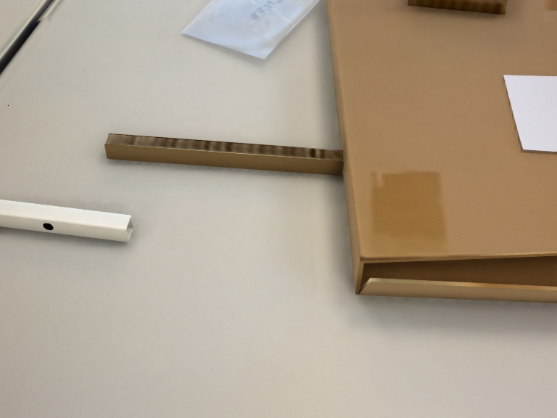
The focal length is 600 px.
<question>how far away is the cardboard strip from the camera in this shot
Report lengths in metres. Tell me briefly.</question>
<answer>Looks like 0.518 metres.</answer>
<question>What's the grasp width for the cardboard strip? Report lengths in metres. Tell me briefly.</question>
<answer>Somewhere near 0.022 metres.</answer>
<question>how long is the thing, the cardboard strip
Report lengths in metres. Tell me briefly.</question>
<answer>Looks like 0.203 metres.</answer>
